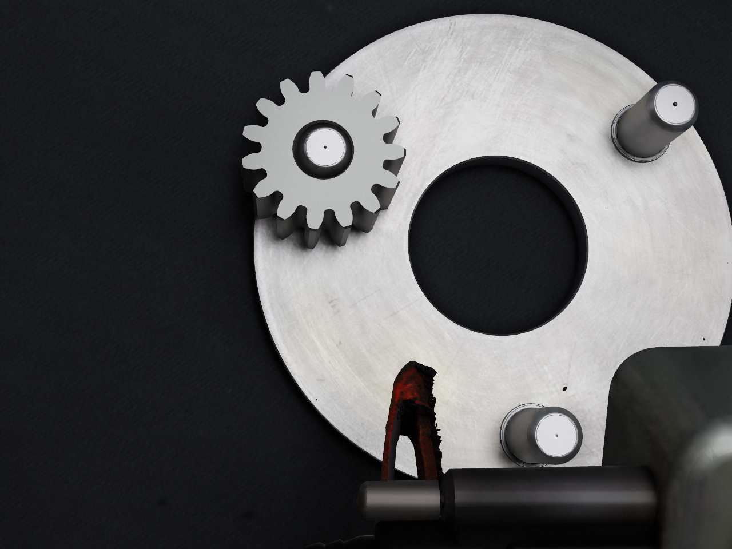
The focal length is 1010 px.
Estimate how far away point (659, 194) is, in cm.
28.9
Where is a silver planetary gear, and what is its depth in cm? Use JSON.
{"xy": [275, 175], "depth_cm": 25.4}
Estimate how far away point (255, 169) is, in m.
0.254
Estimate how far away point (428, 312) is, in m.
0.278
